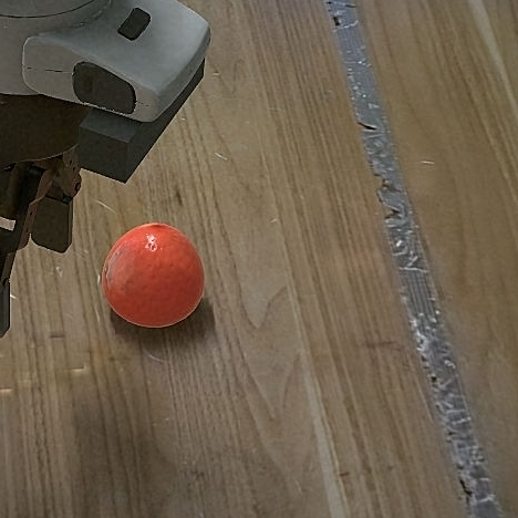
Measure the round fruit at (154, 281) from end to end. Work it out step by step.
Actual size ≈ 6.0 cm
Opposite edges: (129, 230), (175, 323)
Apparent size = √((175 - 129)² + (323 - 230)²) = 104 px
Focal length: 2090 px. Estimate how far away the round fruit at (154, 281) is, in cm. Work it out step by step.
Distance from the camera = focal length · actual size / apparent size = 2090 · 6.0 / 104 = 120.6 cm
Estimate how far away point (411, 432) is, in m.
1.184
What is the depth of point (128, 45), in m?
0.966
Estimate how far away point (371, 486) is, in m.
1.154
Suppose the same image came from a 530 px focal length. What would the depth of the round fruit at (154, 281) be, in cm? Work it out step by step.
Distance from the camera = focal length · actual size / apparent size = 530 · 6.0 / 104 = 30.6 cm
